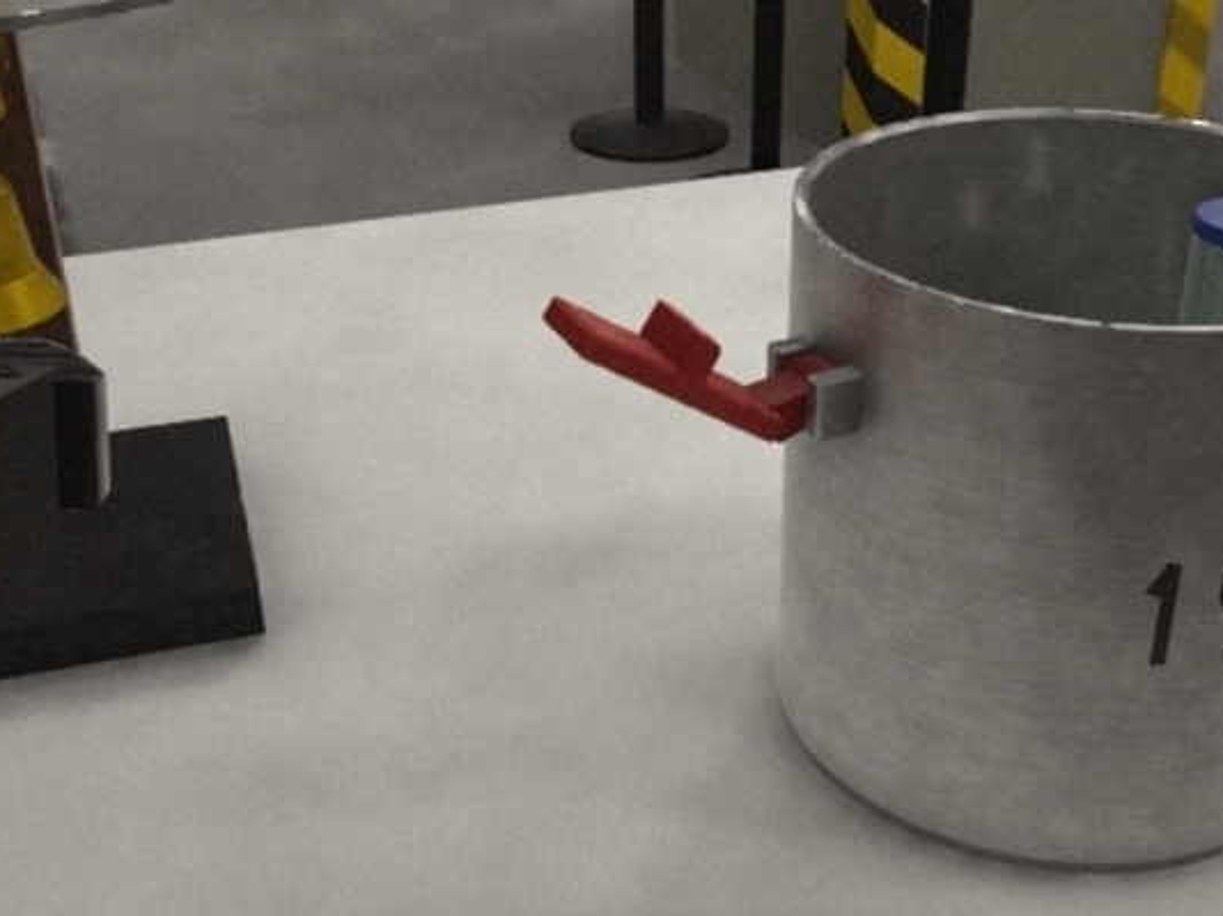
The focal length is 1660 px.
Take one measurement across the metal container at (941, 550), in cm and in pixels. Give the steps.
True size ≈ 21.0 cm
Edges: (891, 824), (1024, 108)
Size in the image = √((1024 - 891)² + (824 - 108)²) = 728 px
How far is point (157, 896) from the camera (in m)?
0.414
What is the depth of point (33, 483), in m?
0.258
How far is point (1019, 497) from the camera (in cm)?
37.4
